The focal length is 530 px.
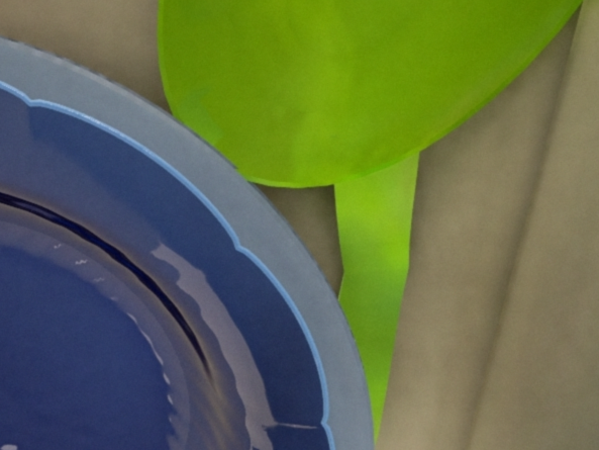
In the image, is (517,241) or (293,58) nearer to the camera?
(293,58)

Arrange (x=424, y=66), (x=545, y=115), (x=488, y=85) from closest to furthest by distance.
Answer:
(x=488, y=85) → (x=424, y=66) → (x=545, y=115)

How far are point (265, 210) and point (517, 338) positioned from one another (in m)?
0.097

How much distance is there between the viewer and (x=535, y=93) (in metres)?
0.162

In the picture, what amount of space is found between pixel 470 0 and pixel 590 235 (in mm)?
67

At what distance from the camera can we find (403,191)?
0.156 meters

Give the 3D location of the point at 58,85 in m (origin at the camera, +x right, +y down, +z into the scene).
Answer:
(-0.058, -0.034, 0.125)

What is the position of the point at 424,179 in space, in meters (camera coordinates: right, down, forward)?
(0.040, -0.015, 0.172)

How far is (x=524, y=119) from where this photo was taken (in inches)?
6.50

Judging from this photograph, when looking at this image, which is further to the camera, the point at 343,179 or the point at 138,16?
the point at 138,16

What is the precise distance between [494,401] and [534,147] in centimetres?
8.7

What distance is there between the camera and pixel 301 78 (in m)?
0.154

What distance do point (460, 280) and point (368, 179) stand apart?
57 mm

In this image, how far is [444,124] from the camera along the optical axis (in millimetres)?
124

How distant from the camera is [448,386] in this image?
20.0 cm

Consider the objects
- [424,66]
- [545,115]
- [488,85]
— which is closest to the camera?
[488,85]

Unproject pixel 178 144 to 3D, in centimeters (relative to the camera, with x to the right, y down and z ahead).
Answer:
(-3.0, -2.0, 12.9)

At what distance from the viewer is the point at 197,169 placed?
0.434ft

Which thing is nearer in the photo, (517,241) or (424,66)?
(424,66)

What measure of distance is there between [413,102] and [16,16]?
0.119 meters

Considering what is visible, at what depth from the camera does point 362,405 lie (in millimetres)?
156

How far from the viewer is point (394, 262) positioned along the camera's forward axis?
6.92 inches
